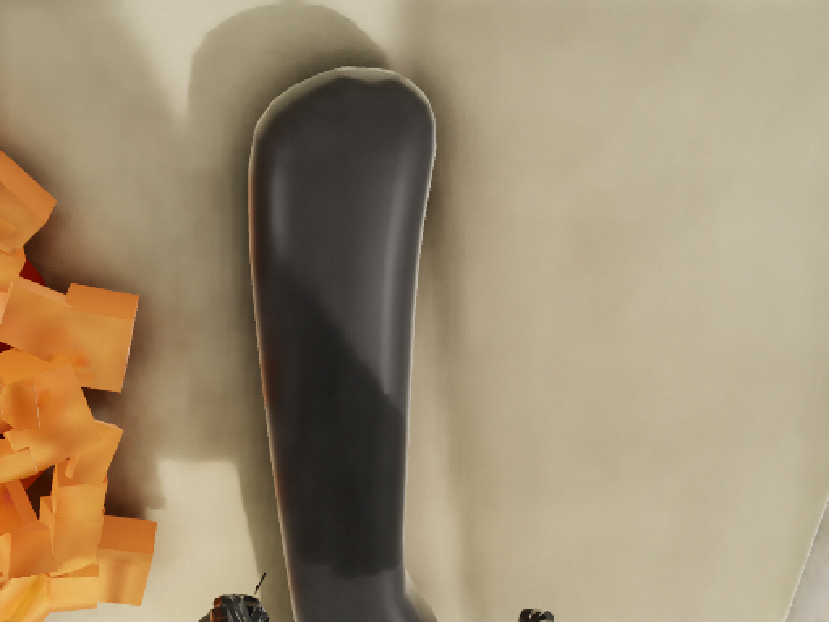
To reach the loose carrot cube near 123,577, the hand has to go left.
To face the black handled kitchen knife head-on, the hand should translate 0cm left and 4cm up.
The side-to-side move that centers the gripper on the spot at 297,519 is 1cm left.
The along-axis distance from the fingertips to the loose carrot cube near 123,577 works out to 1cm.
